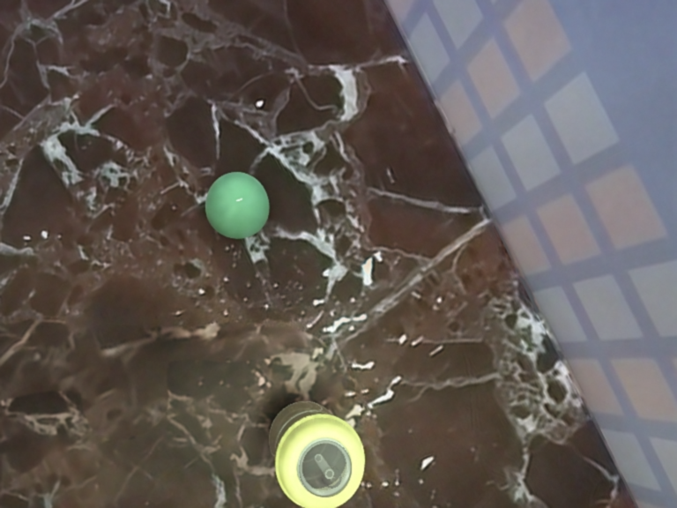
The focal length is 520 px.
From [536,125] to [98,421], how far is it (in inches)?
18.11

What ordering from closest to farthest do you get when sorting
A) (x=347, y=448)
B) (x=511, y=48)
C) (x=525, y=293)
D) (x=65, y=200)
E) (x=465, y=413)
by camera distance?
(x=347, y=448) < (x=511, y=48) < (x=65, y=200) < (x=465, y=413) < (x=525, y=293)

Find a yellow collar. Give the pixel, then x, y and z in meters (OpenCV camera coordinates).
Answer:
[324, 423], at (-0.009, 0.118, 0.359)

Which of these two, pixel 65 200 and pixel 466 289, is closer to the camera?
pixel 65 200

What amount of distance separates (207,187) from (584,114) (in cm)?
33.6

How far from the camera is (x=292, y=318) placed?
0.49 metres

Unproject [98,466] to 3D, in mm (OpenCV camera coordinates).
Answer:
(-206, 182, 443)

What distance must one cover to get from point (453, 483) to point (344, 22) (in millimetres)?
486

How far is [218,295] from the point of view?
48.5 centimetres

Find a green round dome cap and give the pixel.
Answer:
[247,203]

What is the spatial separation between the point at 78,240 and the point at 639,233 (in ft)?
1.56

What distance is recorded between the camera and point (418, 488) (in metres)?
0.49

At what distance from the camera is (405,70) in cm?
56.3

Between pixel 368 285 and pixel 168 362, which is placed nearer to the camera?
pixel 168 362

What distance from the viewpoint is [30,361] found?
1.466 feet

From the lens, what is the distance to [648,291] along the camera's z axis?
1.349ft

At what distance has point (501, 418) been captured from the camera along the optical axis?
515 millimetres

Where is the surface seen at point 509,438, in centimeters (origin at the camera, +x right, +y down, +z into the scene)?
(17.0, 18.3, 51.3)

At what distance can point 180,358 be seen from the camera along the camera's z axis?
1.540ft
